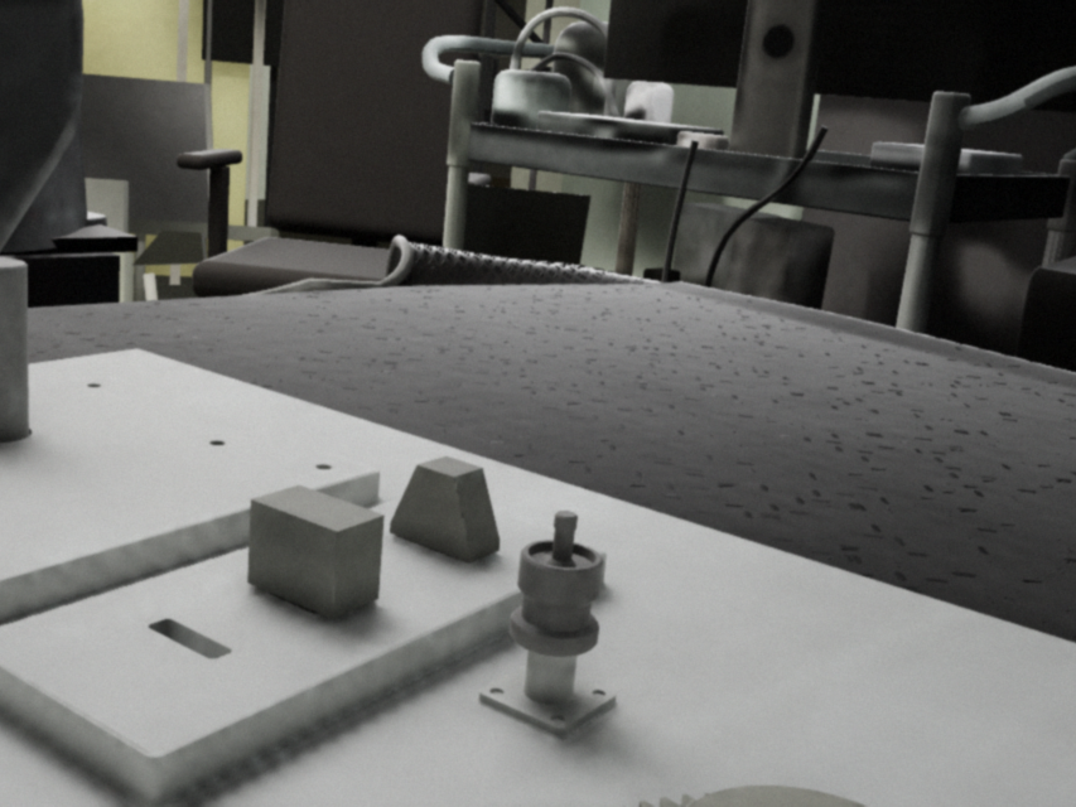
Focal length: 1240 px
Prompt: How wide must the gripper open to fit around the dark grey tapered block at (450, 494) (cm)?
Response: 1.9

Prompt: In terms of depth, which comes first from the camera: the dark grey stepped cylinder at (563, 615) or the dark grey tapered block at (450, 494)?
Response: dark grey stepped cylinder

Prompt: ok so the grey rectangular block at (286, 537) and the grey peg at (0, 329), which one is further away from the camera in this shot
Response: grey peg

